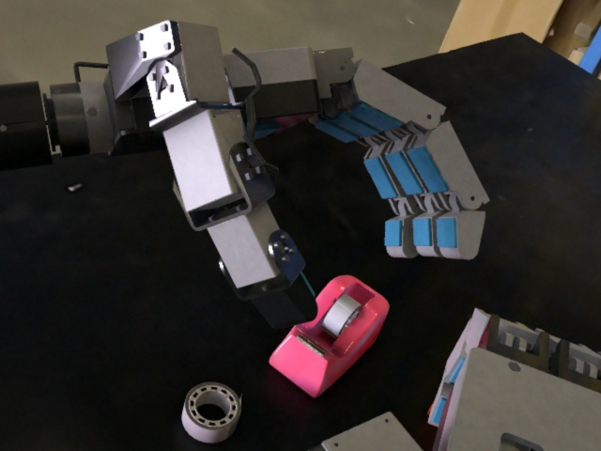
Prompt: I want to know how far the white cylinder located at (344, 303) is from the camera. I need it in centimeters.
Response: Somewhere near 57.7cm.

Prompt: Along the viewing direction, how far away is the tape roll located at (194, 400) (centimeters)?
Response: 51.2cm or so.

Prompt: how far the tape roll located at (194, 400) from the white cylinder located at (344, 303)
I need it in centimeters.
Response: Looks like 14.2cm.

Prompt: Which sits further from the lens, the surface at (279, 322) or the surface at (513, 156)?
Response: Looks like the surface at (513, 156).

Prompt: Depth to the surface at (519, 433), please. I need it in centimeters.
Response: Roughly 26.2cm from the viewpoint.

